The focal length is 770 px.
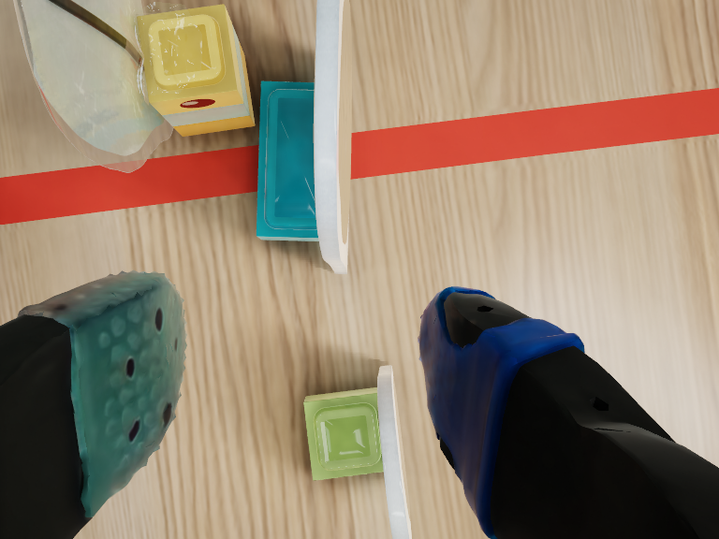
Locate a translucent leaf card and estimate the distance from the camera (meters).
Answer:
(164, 83), 0.269 meters

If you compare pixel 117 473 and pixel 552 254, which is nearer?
pixel 117 473

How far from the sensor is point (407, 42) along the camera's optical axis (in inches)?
13.18

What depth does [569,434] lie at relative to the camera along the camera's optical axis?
3.16 inches

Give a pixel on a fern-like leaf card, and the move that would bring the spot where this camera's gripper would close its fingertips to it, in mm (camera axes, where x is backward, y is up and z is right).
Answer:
(320,116), offset (-58, 39, -1)

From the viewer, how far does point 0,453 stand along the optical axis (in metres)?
0.082

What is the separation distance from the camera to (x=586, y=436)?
0.077m

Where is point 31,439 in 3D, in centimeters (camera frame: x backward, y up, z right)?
(-8.7, -1.9, -3.7)

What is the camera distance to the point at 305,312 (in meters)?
0.329

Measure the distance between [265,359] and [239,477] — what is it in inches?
2.01

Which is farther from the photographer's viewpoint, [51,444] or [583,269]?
[583,269]

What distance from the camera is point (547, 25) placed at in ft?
1.104

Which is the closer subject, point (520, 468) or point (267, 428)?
point (520, 468)

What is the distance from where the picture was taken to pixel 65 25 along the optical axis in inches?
7.81

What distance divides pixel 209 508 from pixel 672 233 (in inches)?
9.13

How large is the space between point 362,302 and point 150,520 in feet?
0.422

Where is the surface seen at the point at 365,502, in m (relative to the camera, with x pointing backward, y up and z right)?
(-0.327, -0.099, 0.003)

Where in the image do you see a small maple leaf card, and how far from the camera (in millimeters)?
[372,422], 305 millimeters

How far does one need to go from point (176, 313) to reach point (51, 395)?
2.6 cm

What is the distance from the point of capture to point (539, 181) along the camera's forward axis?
33.4 cm
